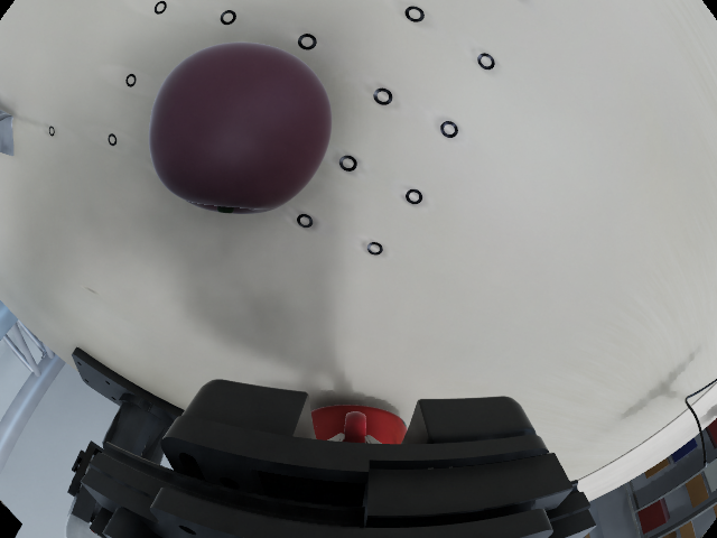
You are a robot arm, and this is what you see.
What's the camera depth reading for point [631, 437]? Tell me briefly.
Close to 28.3 cm.
What's the camera depth reading for point [596, 457]? Tell me briefly.
Close to 31.2 cm.
What's the camera depth reading for point [497, 249]? Tell me briefly.
Close to 12.3 cm.
What's the camera depth reading for point [68, 109]? Tell me briefly.
Close to 8.7 cm.
What's the camera depth reading for point [370, 328]? Tell me briefly.
Close to 15.3 cm.
What's the camera depth reading for point [290, 38]? Tell me briefly.
Close to 8.1 cm.
Give me the depth of point [64, 409]. Tell me briefly.
Around 61.9 cm.
distance from point [68, 109] to point [370, 328]? Tell me briefly.
About 20.4 cm apart.
